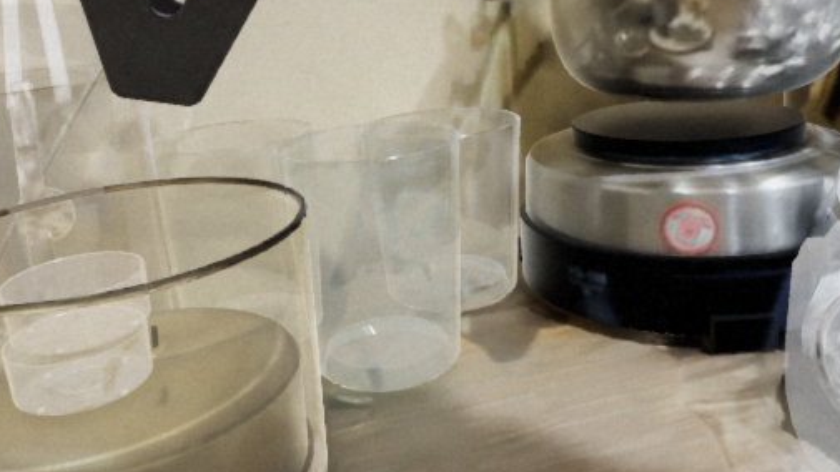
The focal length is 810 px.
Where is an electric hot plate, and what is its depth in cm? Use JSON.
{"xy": [616, 246], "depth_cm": 30.2}
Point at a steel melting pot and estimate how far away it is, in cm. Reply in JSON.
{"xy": [782, 15], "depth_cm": 27.1}
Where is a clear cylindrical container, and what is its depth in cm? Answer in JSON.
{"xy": [215, 349], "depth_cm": 18.2}
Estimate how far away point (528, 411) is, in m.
0.26
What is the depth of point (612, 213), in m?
0.30
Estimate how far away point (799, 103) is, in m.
0.39
